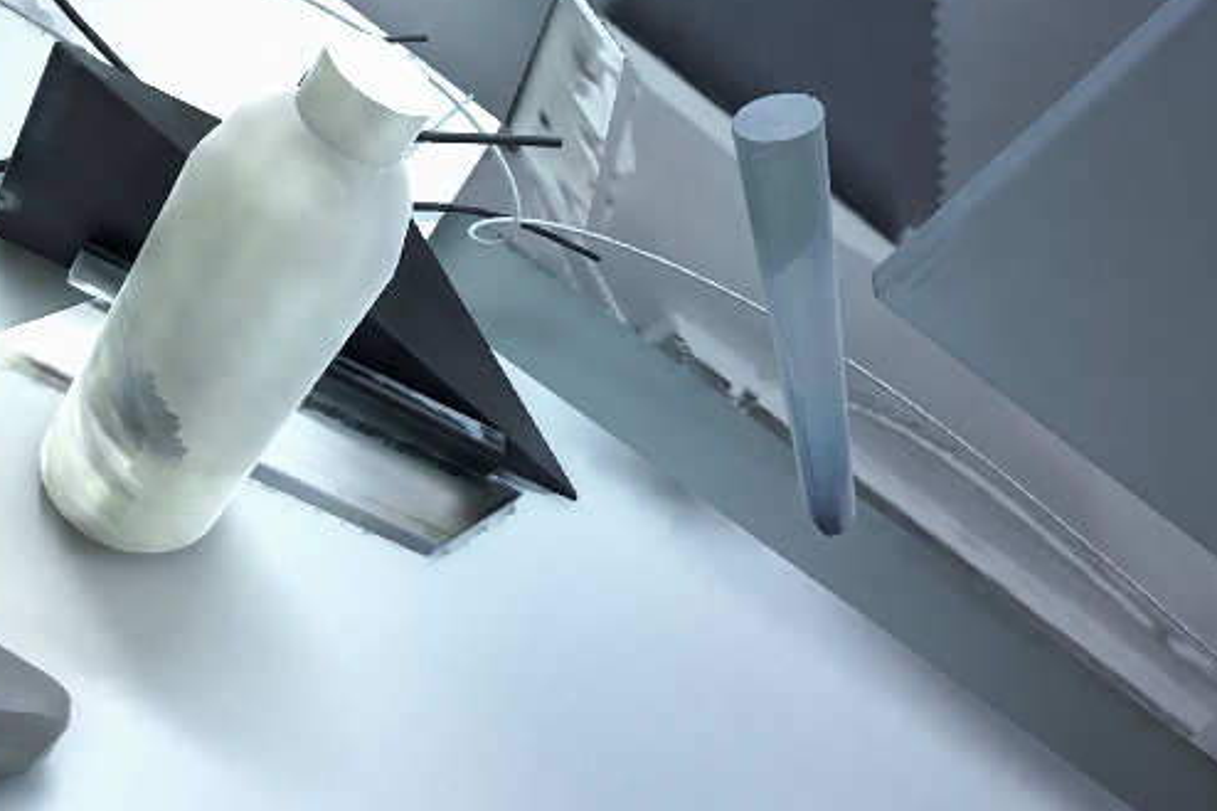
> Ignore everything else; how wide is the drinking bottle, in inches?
2.7 inches
